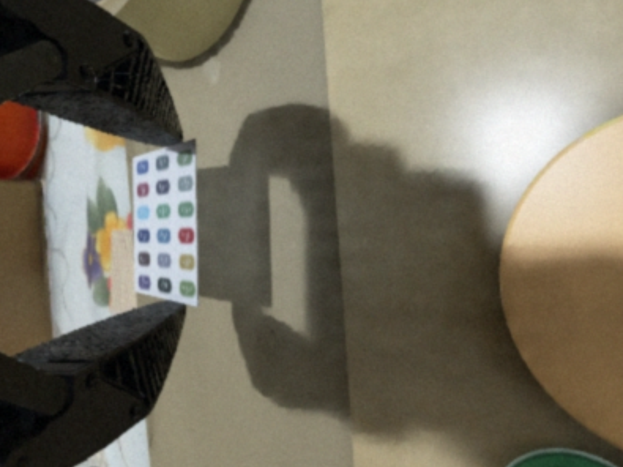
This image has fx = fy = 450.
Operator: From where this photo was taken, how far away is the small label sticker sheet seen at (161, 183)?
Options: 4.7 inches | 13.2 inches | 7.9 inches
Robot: 7.9 inches
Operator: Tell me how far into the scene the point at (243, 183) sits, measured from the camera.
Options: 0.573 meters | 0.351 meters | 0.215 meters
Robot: 0.215 meters
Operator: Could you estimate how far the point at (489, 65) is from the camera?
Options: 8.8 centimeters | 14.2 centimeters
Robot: 14.2 centimeters
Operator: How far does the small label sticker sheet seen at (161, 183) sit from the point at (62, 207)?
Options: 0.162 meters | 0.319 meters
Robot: 0.162 meters
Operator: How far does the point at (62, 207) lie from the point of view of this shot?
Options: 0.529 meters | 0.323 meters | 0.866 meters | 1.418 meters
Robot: 0.323 meters
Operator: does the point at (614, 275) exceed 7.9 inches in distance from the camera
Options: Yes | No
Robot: No
